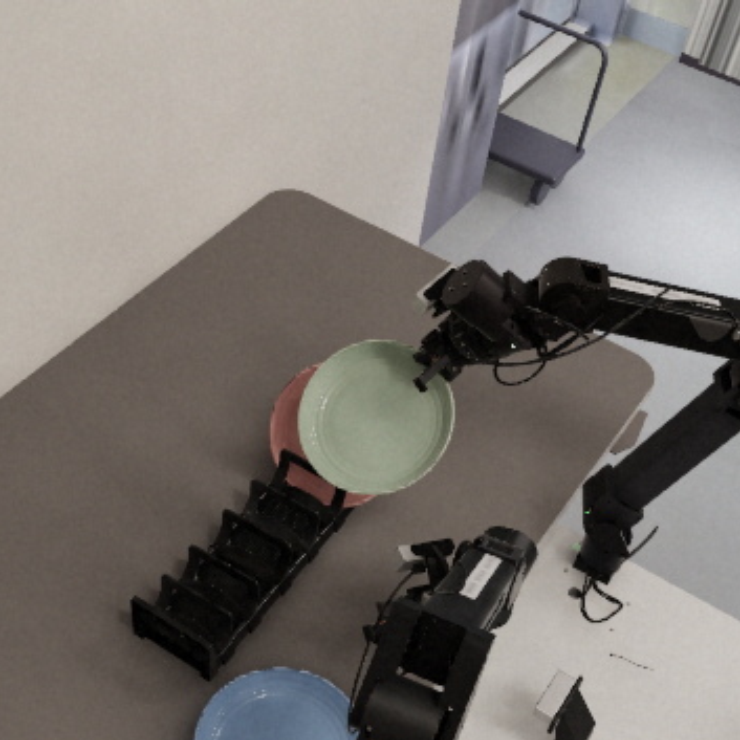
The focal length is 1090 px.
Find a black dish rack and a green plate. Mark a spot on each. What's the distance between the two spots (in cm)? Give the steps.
Black dish rack: at (229, 590), depth ~ 141.1 cm
Green plate: at (388, 418), depth ~ 137.2 cm
Gap in the image plane ~ 29.9 cm
Depth gap = 141.1 - 137.2 = 3.9 cm
Straight-line distance = sqrt(gap in the image plane**2 + depth gap**2) = sqrt(29.9**2 + 3.9**2) = 30.2 cm
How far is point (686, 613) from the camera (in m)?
1.45
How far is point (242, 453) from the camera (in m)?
1.57
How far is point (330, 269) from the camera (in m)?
1.84
